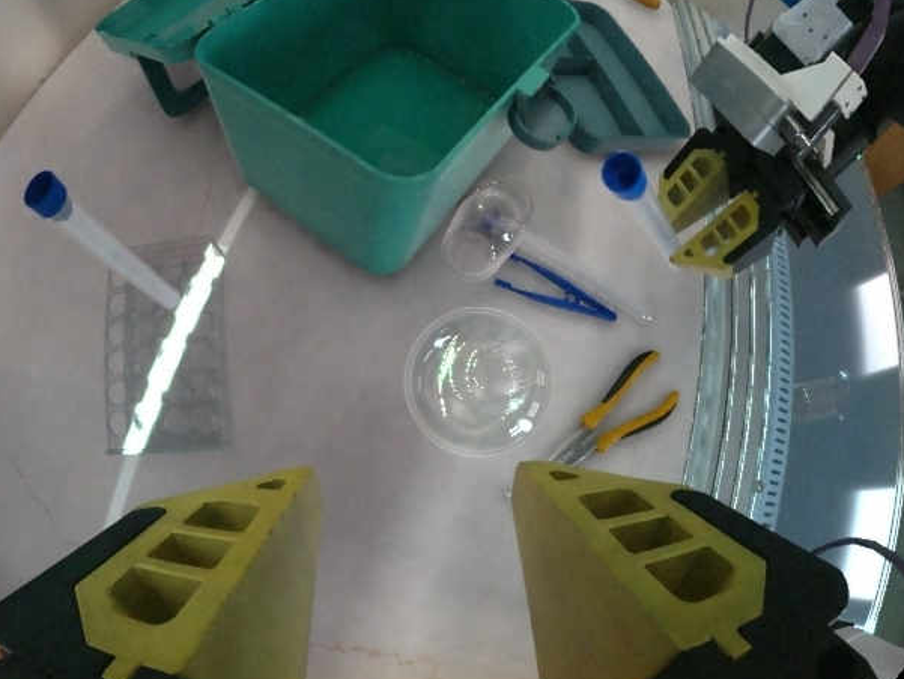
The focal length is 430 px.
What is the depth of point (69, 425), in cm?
22.6
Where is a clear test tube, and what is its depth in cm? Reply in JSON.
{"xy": [640, 210], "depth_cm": 14.7}
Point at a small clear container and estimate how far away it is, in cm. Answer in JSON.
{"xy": [488, 234], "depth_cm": 24.2}
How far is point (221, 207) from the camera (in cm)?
29.2
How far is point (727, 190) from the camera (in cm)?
19.6
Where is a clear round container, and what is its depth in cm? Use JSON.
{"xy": [455, 377], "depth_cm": 22.3}
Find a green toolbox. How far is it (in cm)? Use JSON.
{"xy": [403, 122], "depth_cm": 33.4}
